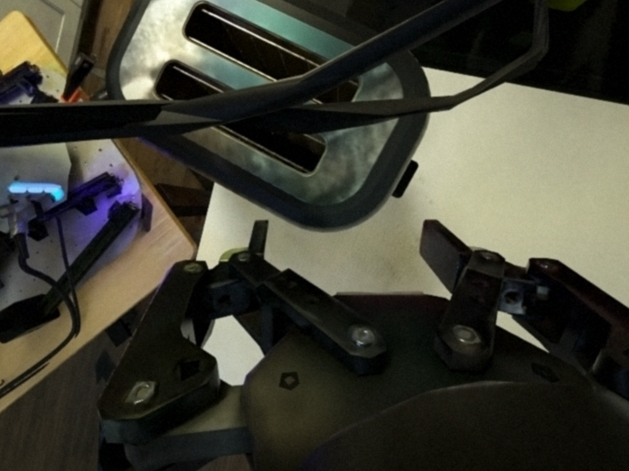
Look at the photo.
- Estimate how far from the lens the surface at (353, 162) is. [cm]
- 19.0 centimeters
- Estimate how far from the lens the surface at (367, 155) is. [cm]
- 18.9 centimeters
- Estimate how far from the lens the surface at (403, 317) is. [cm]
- 9.3 centimeters
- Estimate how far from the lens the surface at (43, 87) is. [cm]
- 55.0 centimeters
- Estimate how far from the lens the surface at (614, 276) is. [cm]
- 37.2 centimeters
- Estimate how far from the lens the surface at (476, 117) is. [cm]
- 35.8 centimeters
